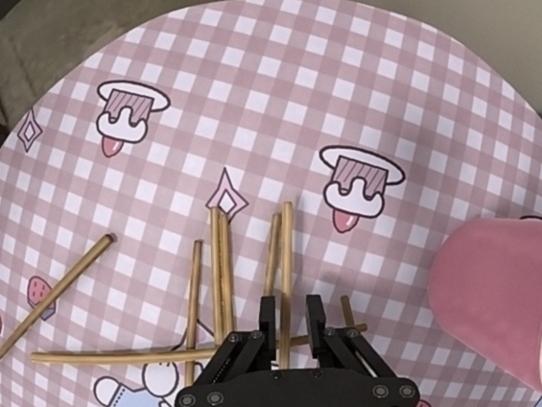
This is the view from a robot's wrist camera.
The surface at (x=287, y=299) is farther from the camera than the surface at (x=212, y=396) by 7.1 cm.
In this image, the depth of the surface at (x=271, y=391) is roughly 11.5 cm.
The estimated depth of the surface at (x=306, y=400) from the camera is 11.0 cm.
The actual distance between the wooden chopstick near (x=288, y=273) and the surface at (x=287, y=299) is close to 1.5 cm.
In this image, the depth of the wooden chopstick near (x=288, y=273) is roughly 18.2 cm.
